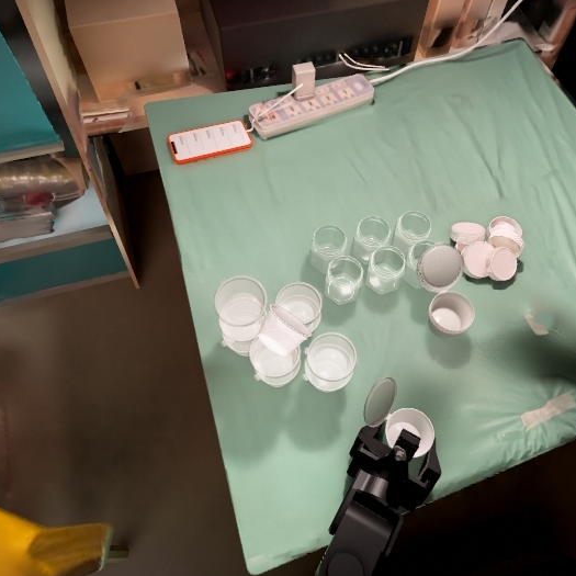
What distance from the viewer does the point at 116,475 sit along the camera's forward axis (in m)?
1.287

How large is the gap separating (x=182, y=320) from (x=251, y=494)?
2.614ft

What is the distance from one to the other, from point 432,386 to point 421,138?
506 millimetres

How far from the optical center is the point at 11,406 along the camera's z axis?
136.4cm

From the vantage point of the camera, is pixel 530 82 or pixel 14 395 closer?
pixel 530 82

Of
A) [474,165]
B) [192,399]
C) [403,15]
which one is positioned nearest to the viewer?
[474,165]

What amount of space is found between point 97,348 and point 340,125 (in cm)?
87.7

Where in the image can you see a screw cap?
(499, 266)

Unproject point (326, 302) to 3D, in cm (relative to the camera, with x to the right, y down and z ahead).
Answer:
(6.4, 2.4, 87.0)

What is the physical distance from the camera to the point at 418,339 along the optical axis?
2.756 ft

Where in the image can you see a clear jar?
(385, 263)

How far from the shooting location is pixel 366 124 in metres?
1.048

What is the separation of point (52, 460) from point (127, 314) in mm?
409

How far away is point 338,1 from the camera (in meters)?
1.034

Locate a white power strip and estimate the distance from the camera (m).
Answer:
(329,99), 1.038 m

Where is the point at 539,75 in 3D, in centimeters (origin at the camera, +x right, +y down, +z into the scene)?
(54.4, -46.1, 111.5)

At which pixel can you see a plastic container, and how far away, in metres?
[281,324], 0.687 metres

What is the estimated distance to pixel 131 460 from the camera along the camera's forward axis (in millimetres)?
1303

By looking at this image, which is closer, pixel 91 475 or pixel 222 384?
pixel 222 384

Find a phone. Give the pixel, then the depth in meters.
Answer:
(198,142), 1.016 meters

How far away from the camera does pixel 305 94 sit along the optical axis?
1.037 m

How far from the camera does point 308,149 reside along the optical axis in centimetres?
101.8
